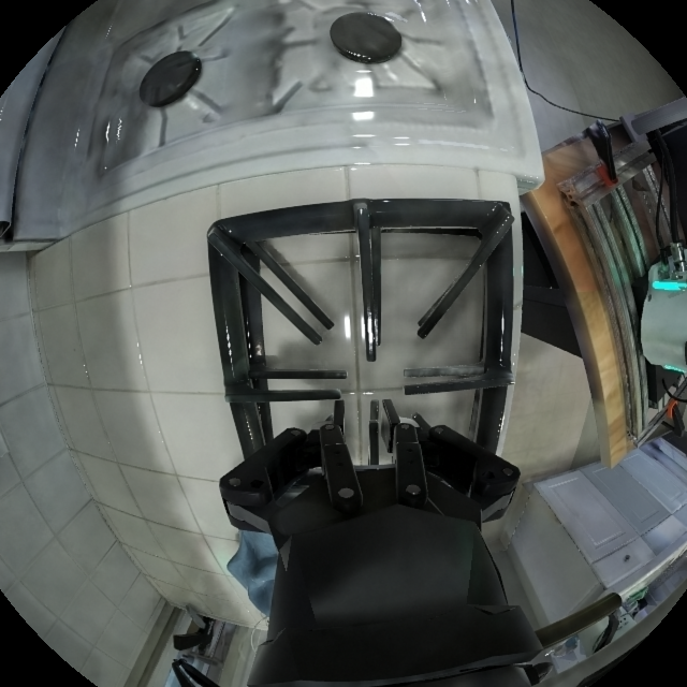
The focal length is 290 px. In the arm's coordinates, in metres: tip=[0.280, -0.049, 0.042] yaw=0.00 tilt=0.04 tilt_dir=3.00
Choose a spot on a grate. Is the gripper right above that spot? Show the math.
Grate: pixel (479, 212)
Going straight down, the gripper lands at: (361, 385)
Error right in the picture: about 0.082 m
Error up in the picture: about 0.143 m
Picture right, in the arm's axes = (cos(yaw), sin(yaw)) = (cos(0.00), sin(0.00)) = (1.000, 0.000)
Picture up, in the arm's axes = (-sin(yaw), cos(yaw)) = (0.000, 1.000)
Move = error right * picture right + error up * picture up = 0.082 * (1.000, 0.000) + 0.143 * (0.000, 1.000) = (0.082, 0.143) m
Target = tip + move = (0.280, -0.049) + (0.082, 0.143) = (0.362, 0.094) m
Distance to move = sqrt(0.082^2 + 0.143^2) = 0.165 m
Lined up (within 0.02 m)? 0.165 >= 0.02, so no
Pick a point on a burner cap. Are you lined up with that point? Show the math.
Burner cap: pixel (156, 87)
Going straight down, the gripper lands at: (361, 385)
Error right in the picture: about -0.237 m
Error up in the picture: about 0.342 m
Picture right, in the arm's axes = (cos(yaw), sin(yaw)) = (cos(0.00), sin(0.00)) = (1.000, 0.000)
Picture up, in the arm's axes = (-sin(yaw), cos(yaw)) = (0.000, 1.000)
Move = error right * picture right + error up * picture up = -0.237 * (1.000, 0.000) + 0.342 * (0.000, 1.000) = (-0.237, 0.342) m
Target = tip + move = (0.280, -0.049) + (-0.237, 0.342) = (0.043, 0.293) m
Distance to move = sqrt((-0.237)^2 + 0.342^2) = 0.416 m
Lined up (within 0.02 m)? 0.416 >= 0.02, so no
